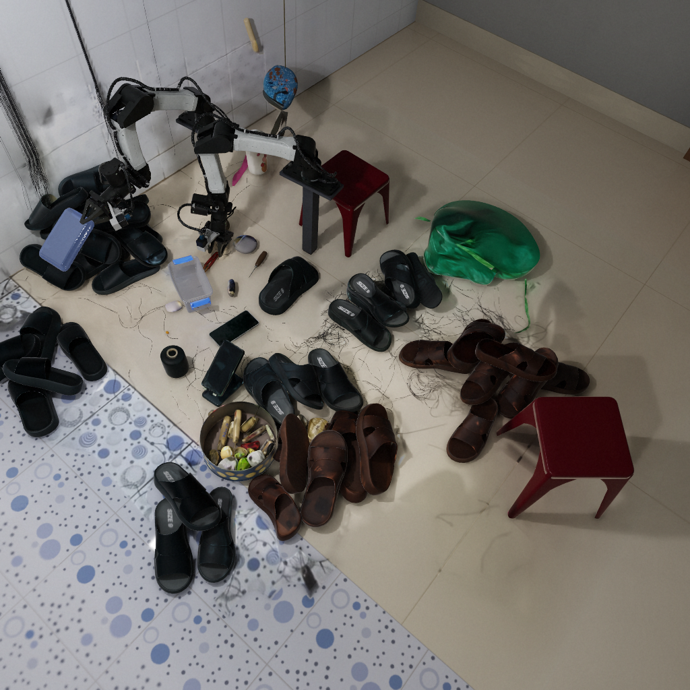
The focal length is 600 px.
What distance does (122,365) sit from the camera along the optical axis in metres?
2.007

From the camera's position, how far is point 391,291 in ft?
7.282

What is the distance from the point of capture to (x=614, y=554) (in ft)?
5.806

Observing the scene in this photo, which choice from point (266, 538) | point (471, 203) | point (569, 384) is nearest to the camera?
point (266, 538)

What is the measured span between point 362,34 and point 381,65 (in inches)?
6.61

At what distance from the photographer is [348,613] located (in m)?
1.634

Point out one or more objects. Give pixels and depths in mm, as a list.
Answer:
- dark red stool (593, 453): 1614 mm
- black slipper (172, 528): 1700 mm
- blue box lid (63, 252): 1938 mm
- black slide (146, 244): 2164 mm

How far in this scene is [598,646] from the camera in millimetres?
1630

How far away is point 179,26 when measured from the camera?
2.123 m

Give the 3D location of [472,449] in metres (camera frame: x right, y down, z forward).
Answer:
(0.401, 0.329, 1.902)

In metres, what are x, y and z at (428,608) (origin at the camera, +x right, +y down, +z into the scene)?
(0.230, 0.724, 1.654)

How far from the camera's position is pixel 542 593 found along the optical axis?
169.5 centimetres

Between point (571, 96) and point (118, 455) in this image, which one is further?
point (571, 96)

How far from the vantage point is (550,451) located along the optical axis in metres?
1.608

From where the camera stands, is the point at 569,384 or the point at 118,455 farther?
the point at 569,384

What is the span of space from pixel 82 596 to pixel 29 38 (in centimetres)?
158.0

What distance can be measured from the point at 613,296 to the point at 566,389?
1.694 ft

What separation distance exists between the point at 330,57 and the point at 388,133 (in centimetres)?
51.3
